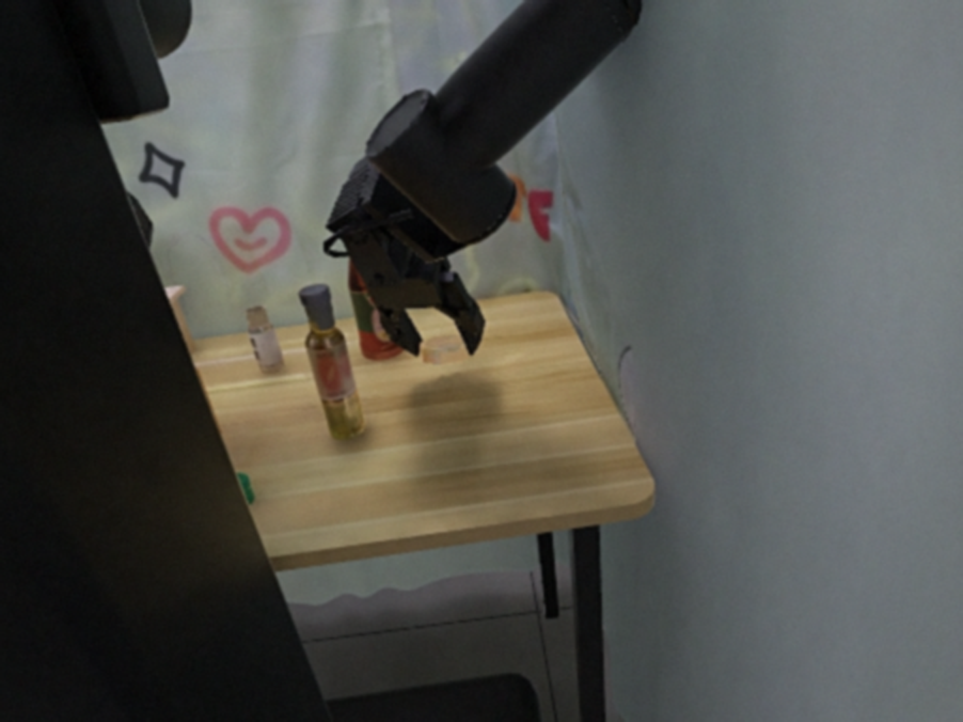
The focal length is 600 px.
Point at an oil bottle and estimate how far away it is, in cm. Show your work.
Position in the image: (343, 399)
Endpoints: (316, 383), (353, 374)
Size in the image = √((353 − 316)² + (383 − 374)²) = 38 px
Physical size ≈ 4.2 cm
Distance from the camera = focal length × physical size ÷ size in the image = 600 × 4.2 ÷ 38 = 66.3 cm
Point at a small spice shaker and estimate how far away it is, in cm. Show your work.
Position in the image: (268, 354)
Endpoints: (253, 306), (275, 373)
Size in the image = √((275 − 253)² + (373 − 306)²) = 71 px
Physical size ≈ 10.2 cm
Distance from the camera = focal length × physical size ÷ size in the image = 600 × 10.2 ÷ 71 = 86.2 cm
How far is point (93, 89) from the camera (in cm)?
32.3
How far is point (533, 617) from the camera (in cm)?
133.7
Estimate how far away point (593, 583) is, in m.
0.703
